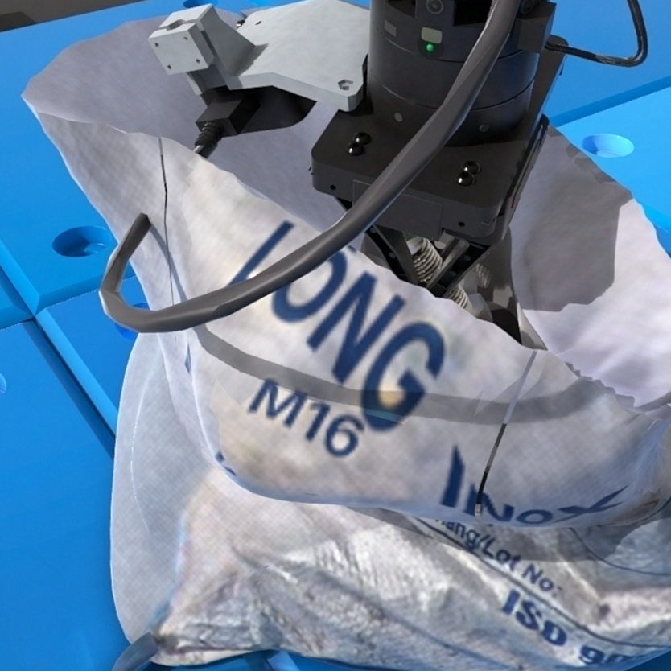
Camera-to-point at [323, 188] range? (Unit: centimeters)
30.8 cm
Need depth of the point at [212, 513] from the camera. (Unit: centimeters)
36.2 cm
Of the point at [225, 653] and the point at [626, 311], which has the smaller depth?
The point at [626, 311]
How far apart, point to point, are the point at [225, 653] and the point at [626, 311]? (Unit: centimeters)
20.9 cm
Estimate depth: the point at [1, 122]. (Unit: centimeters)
78.7 cm
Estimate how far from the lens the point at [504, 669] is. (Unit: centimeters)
35.1 cm
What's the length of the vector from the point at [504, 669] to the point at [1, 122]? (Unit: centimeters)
64.0 cm
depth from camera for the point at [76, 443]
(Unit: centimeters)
48.1 cm
